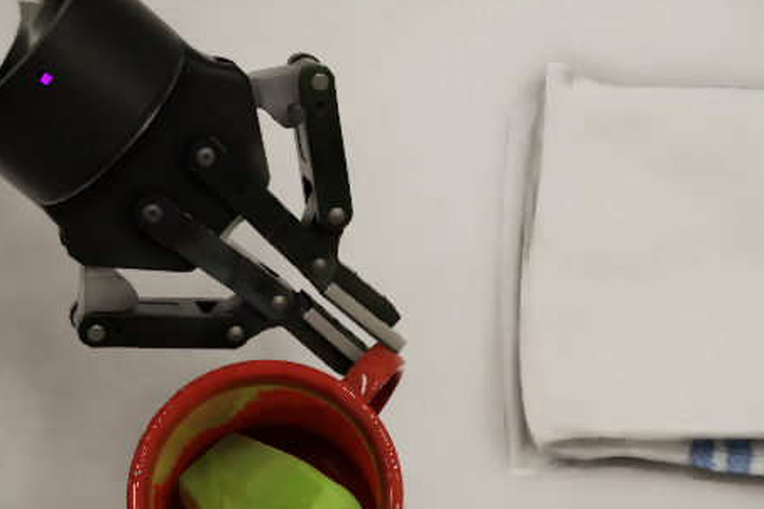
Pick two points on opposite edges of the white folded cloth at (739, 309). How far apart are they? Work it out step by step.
Physical size ≈ 14.6 cm
Endpoints: (734, 473), (746, 88)
Size in the image = √((746 - 734)² + (473 - 88)²) = 385 px
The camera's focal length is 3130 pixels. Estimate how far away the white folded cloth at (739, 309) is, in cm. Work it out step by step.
Depth = focal length · physical size / size in the image = 3130 · 14.6 / 385 = 118.7 cm
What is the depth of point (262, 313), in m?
1.06
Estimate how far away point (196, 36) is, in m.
1.22
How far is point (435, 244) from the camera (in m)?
1.20
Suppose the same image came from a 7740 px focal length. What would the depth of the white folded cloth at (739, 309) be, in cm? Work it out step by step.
Depth = focal length · physical size / size in the image = 7740 · 14.6 / 385 = 293.5 cm
